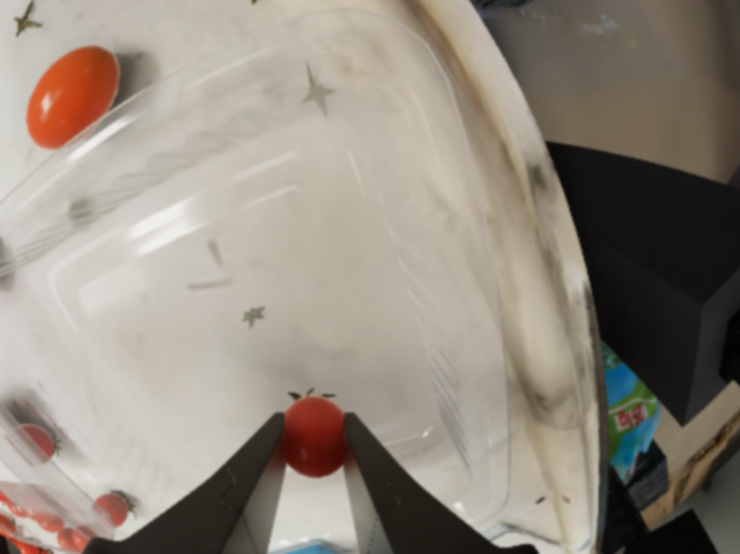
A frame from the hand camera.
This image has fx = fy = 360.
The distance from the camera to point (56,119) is 0.065 m.
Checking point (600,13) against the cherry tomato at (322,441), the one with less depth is the cherry tomato at (322,441).
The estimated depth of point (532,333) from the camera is 0.120 m.
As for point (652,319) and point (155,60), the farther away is point (652,319).
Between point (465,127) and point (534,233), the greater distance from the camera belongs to point (534,233).
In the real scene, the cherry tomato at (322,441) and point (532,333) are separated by 0.080 m, point to point.
